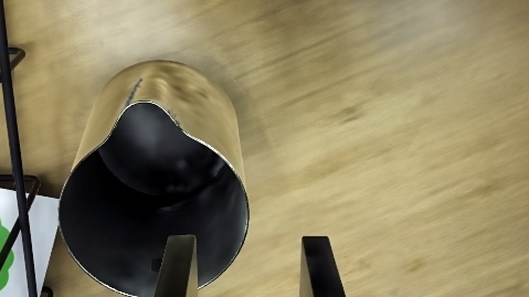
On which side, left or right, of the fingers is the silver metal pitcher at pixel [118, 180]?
left
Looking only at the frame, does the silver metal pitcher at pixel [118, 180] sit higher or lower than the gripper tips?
higher
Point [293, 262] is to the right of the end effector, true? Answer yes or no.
yes
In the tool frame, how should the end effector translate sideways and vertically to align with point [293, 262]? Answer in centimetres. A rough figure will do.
right by 3 centimetres, down by 9 centimetres
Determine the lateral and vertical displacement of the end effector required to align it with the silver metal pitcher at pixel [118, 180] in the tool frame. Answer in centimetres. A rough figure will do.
left by 7 centimetres, down by 3 centimetres
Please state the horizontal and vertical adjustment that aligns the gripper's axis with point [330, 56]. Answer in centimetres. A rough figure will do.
right by 4 centimetres, up by 3 centimetres
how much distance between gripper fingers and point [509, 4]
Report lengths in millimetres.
201 millimetres
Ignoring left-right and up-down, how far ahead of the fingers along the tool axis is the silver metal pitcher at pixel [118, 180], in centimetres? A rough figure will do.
12 centimetres
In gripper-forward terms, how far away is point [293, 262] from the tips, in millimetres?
130 millimetres
